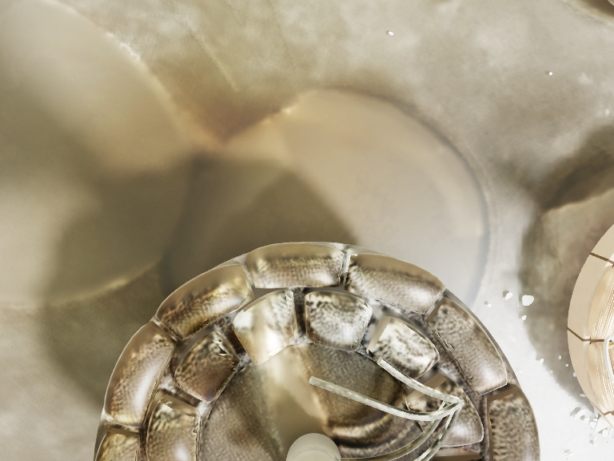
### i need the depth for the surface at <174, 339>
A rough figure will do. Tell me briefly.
6 inches from the camera.

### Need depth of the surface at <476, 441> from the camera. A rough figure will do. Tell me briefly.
It's about 6 inches away.

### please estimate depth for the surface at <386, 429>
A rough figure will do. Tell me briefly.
About 6 inches from the camera.

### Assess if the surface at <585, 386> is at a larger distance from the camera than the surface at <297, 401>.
Yes

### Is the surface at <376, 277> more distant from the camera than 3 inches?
Yes

